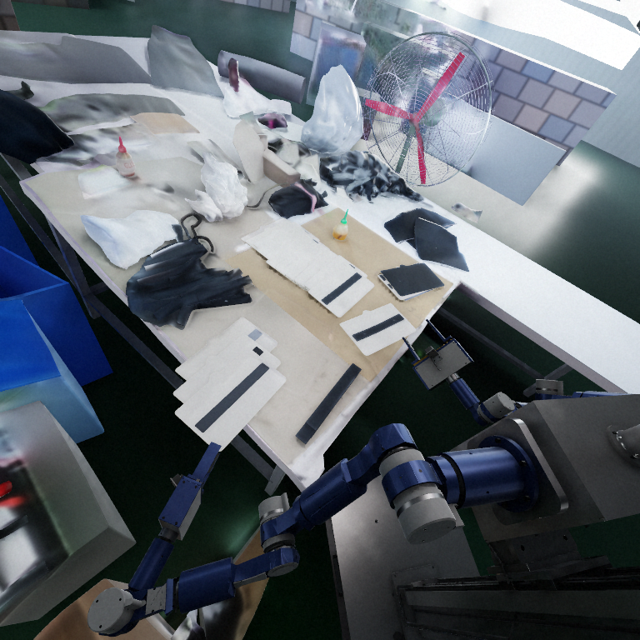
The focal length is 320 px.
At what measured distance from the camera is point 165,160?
1591 millimetres

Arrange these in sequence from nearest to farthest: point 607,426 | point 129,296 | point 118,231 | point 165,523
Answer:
1. point 607,426
2. point 165,523
3. point 129,296
4. point 118,231

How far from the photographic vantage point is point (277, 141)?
195.2cm

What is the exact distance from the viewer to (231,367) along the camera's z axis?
949 millimetres

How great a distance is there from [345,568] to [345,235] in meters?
1.303

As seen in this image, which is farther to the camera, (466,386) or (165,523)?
(466,386)

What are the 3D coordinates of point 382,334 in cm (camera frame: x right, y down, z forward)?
(23.5, 5.5, 119.6)

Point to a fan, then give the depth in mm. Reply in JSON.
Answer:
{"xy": [423, 168], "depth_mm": 2002}

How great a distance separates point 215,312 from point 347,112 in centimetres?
157.7

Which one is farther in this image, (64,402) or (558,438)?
(64,402)

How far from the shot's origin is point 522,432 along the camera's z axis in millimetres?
522

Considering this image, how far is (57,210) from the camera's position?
1.194m

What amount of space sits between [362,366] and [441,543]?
742 millimetres

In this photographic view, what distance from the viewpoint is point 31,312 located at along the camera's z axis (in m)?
1.137

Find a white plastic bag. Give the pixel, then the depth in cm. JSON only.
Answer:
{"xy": [134, 237], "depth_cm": 111.5}

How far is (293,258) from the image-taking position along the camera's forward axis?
1.327 metres

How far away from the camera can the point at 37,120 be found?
1.442 meters

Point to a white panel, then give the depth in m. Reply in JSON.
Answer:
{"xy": [345, 297], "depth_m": 1.270}

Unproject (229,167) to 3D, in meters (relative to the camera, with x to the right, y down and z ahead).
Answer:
(-0.404, -0.679, 1.428)

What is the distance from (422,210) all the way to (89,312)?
1963mm
